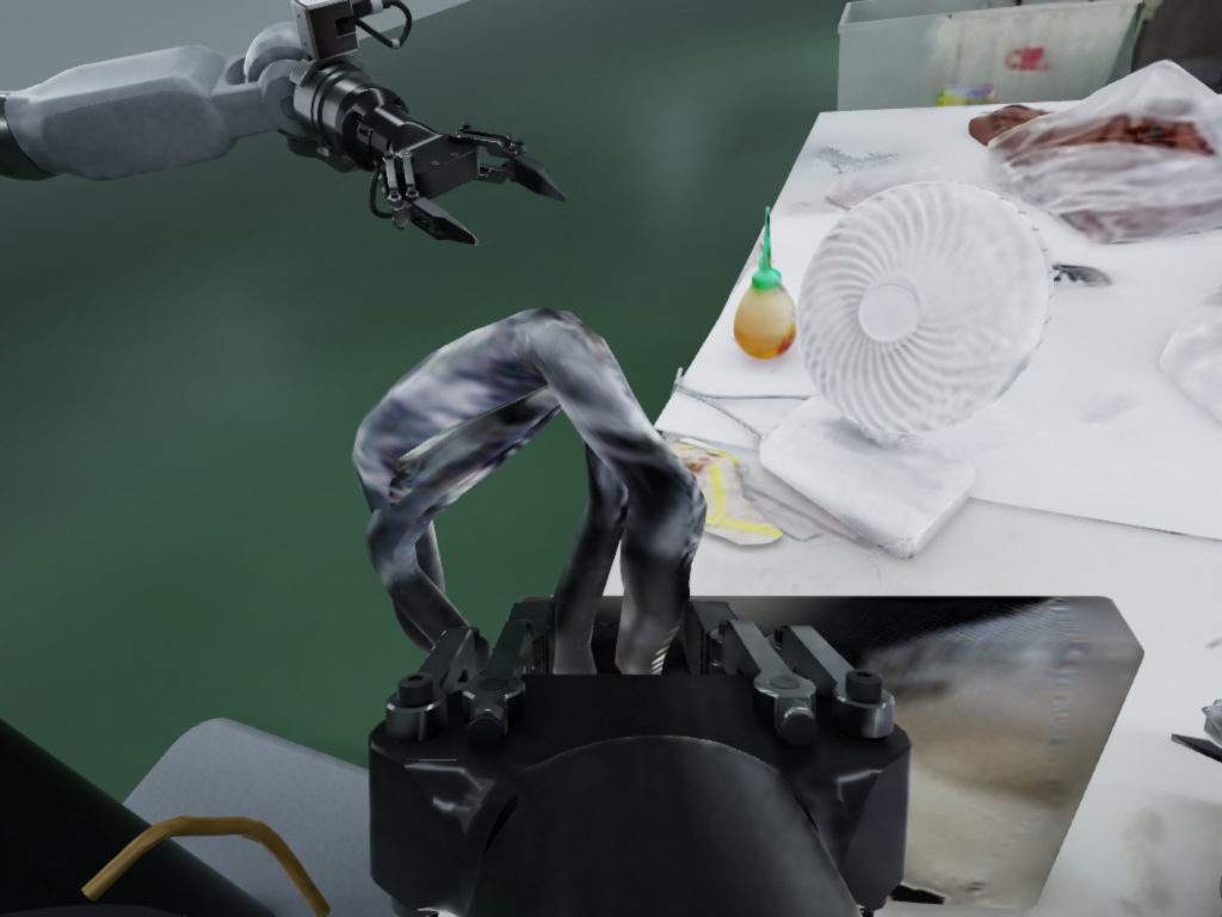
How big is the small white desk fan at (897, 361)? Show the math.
Actual span ≈ 22.5 cm
Edges: (827, 510), (979, 187)
Span in the image = √((979 - 827)² + (510 - 187)²) = 357 px
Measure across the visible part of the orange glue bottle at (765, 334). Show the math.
Actual span ≈ 6.6 cm
Edges: (765, 290), (765, 359)
Span in the image = 359 - 290 = 69 px
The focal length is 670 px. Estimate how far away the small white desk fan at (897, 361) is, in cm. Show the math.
Depth = focal length · actual span / span in the image = 670 · 22.5 / 357 = 42.2 cm
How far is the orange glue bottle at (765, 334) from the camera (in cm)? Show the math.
Depth = focal length · actual span / span in the image = 670 · 6.6 / 69 = 64.1 cm
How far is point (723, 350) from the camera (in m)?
0.675
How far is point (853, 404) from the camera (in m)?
0.454
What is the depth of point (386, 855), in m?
0.108
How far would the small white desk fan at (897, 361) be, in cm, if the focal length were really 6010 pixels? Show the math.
Depth = focal length · actual span / span in the image = 6010 · 22.5 / 357 = 378.8 cm
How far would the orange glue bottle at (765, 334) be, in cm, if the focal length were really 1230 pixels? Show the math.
Depth = focal length · actual span / span in the image = 1230 · 6.6 / 69 = 117.7 cm
